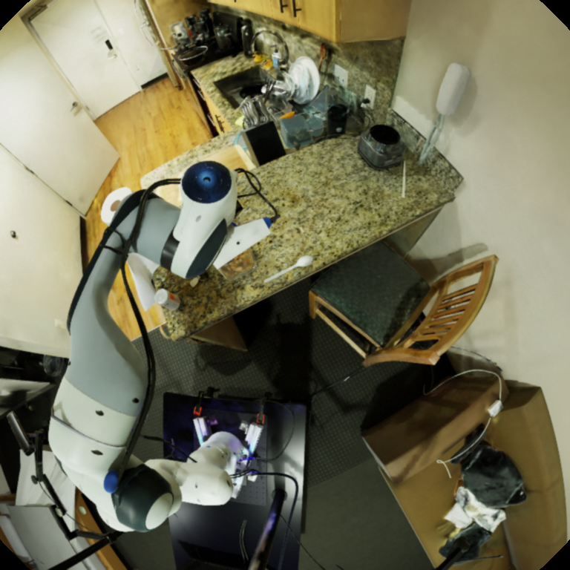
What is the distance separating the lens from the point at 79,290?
271 millimetres

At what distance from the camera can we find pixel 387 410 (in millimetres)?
1517

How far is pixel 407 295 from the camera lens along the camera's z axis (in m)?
1.10

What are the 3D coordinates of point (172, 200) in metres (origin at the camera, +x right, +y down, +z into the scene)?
(-0.518, -0.388, 1.096)

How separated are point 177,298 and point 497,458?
1608 mm

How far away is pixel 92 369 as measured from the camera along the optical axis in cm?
22.8

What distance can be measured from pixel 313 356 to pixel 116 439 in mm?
1533

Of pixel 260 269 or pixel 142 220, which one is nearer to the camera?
pixel 142 220

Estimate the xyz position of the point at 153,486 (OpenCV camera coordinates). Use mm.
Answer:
(-170, 260, 240)

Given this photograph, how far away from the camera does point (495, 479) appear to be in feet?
2.45

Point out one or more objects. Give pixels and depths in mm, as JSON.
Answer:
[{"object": "wooden chair", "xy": [393, 287], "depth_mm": 1112}, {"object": "white bottle", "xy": [162, 300], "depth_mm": 739}, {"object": "dark container", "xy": [384, 143], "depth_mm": 837}]

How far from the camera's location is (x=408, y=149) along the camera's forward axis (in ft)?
3.15

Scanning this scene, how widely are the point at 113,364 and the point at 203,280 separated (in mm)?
622

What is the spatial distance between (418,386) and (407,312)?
80.1 centimetres

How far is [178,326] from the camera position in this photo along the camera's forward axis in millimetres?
819

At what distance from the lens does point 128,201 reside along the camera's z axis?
12.88 inches

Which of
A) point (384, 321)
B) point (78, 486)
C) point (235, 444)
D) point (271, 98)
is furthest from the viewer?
point (271, 98)

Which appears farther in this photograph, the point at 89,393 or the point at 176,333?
the point at 176,333
